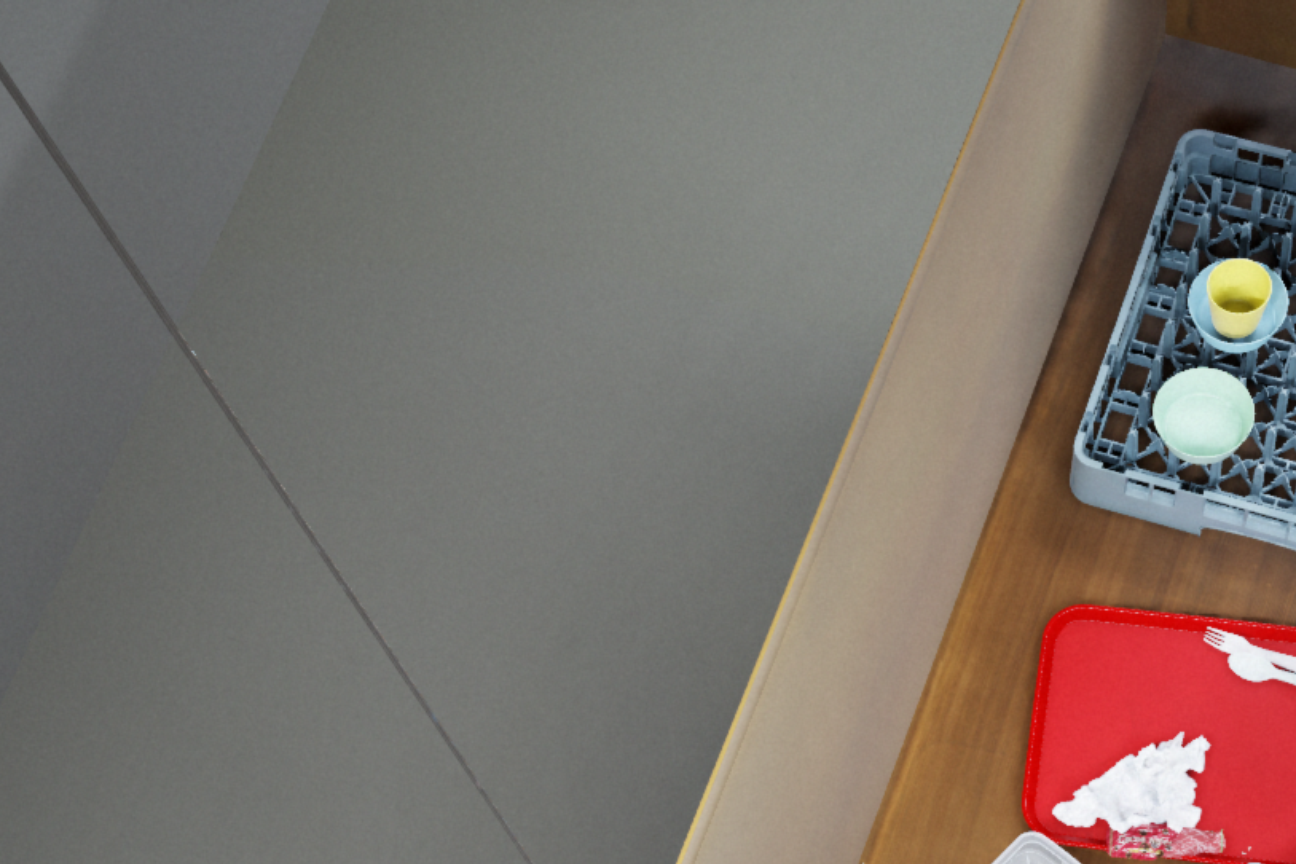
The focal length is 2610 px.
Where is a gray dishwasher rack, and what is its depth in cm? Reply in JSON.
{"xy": [1119, 493], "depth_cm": 316.9}
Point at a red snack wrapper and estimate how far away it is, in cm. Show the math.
Position in the image: (1158, 845)
Edge pixels: (1106, 841), (1225, 841)
Size in pixels = 1225 - 1106 = 119 px
True size ≈ 13.7 cm
Distance from the camera = focal length · true size / size in pixels = 2610 · 13.7 / 119 = 300.5 cm
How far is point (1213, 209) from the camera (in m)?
3.341
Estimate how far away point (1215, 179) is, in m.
3.285
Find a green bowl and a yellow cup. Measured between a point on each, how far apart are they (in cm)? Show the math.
Green bowl: at (1220, 412), depth ≈ 314.7 cm
Yellow cup: at (1228, 295), depth ≈ 319.4 cm
Difference across the image ≈ 14.6 cm
Depth difference = 319.4 - 314.7 = 4.7 cm
Straight-line distance = √(difference across the image² + depth difference²) = √(14.6² + 4.7²) = 15.3 cm
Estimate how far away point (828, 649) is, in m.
2.582
